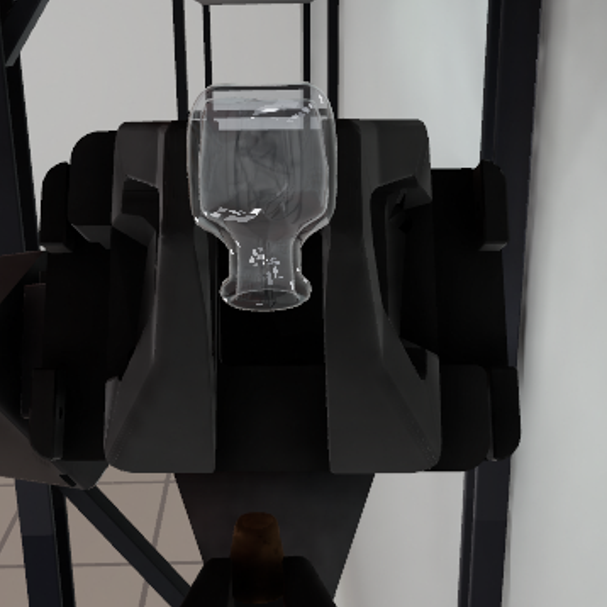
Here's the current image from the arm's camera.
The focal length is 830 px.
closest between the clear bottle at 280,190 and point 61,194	the clear bottle at 280,190
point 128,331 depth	15.7 cm
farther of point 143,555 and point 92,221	point 143,555
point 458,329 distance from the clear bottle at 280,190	10.7 cm
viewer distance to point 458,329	18.5 cm
